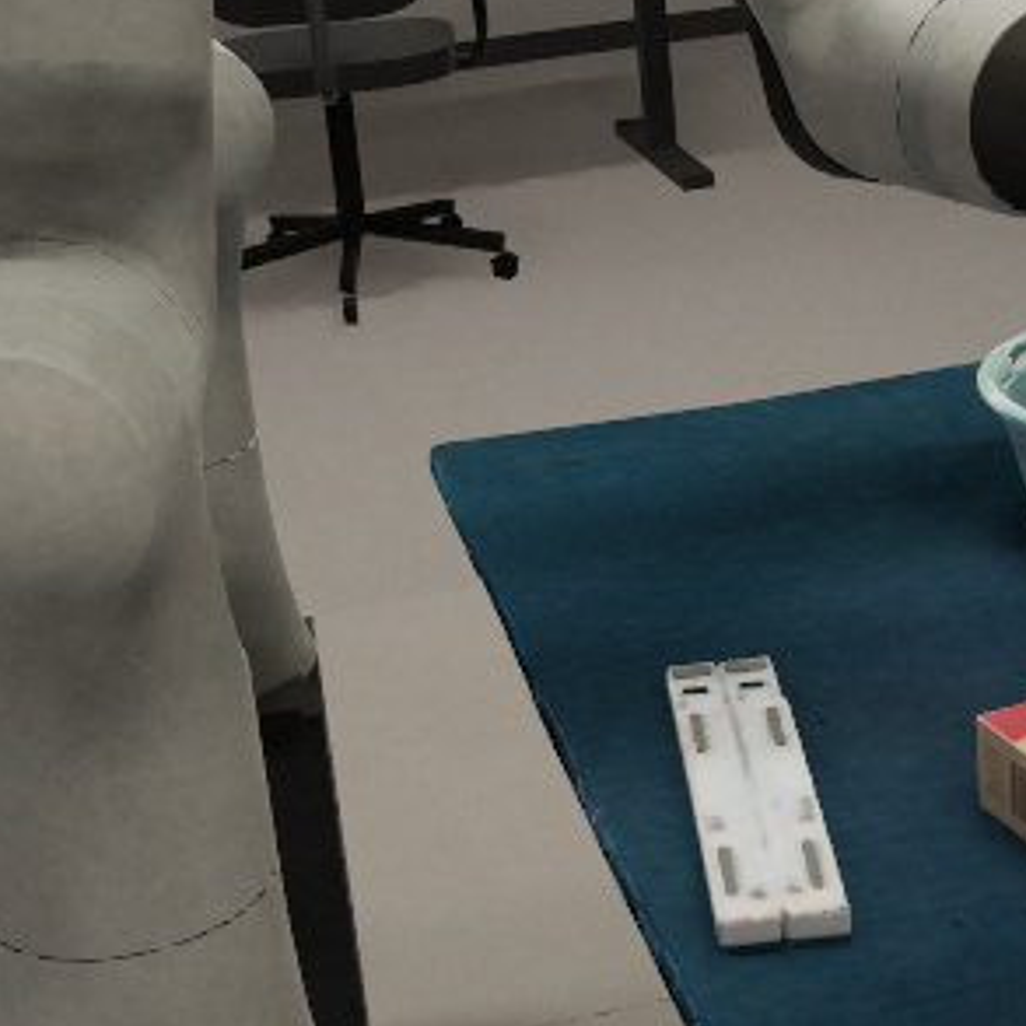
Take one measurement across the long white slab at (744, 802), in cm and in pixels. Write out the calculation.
True size ≈ 6.2 cm
Endpoints: (693, 813), (815, 789)
Size in the image = √((815 − 693)² + (813 − 789)²) = 124 px
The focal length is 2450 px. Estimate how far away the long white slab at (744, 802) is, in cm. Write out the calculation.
Depth = focal length × true size ÷ size in the image = 2450 × 6.2 ÷ 124 = 122.5 cm
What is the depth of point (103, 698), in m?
0.814
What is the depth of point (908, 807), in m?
1.206
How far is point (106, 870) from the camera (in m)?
0.848
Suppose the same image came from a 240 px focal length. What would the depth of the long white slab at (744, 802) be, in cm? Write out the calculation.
Depth = focal length × true size ÷ size in the image = 240 × 6.2 ÷ 124 = 12.0 cm
